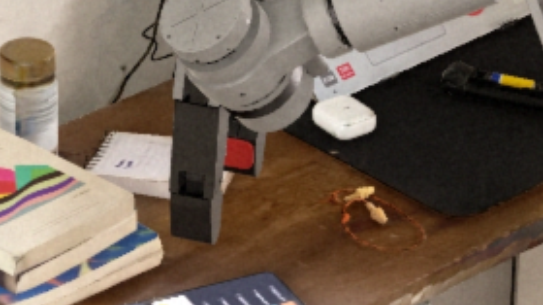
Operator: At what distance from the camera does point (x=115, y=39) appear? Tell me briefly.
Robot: Around 410 cm.
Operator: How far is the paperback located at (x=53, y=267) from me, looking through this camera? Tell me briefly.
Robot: It's roughly 365 cm from the lens.
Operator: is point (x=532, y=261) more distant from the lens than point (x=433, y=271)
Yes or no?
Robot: yes
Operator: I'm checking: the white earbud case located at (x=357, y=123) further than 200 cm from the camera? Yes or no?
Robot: yes
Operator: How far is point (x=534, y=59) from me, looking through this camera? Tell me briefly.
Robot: 409 cm.
